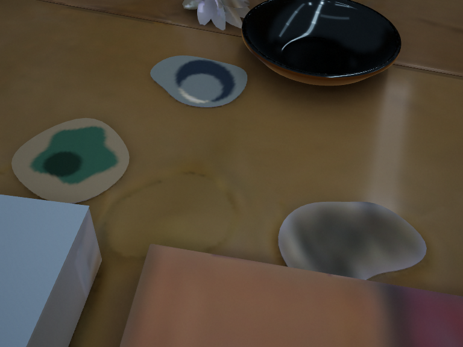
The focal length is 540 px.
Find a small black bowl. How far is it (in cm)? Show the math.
Pixel: (278, 35)
Opposite edges: (244, 42), (401, 42)
Apparent size = 401 - 244 = 157 px
Real size: about 9.8 cm
Depth = focal length * real size / apparent size = 540 * 9.8 / 157 = 33.7 cm
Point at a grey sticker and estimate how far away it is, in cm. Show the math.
Pixel: (342, 250)
Opposite edges: (281, 226), (426, 250)
Apparent size = sqrt((426 - 281)^2 + (250 - 226)^2) = 147 px
Real size: about 6.8 cm
Depth = focal length * real size / apparent size = 540 * 6.8 / 147 = 25.0 cm
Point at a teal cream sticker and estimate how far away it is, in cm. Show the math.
Pixel: (47, 157)
Opposite edges: (24, 186), (121, 138)
Apparent size = sqrt((121 - 24)^2 + (186 - 138)^2) = 108 px
Real size: about 5.7 cm
Depth = focal length * real size / apparent size = 540 * 5.7 / 108 = 28.5 cm
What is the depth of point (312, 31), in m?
0.372
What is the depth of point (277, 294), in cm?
20.7
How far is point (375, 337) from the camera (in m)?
0.195
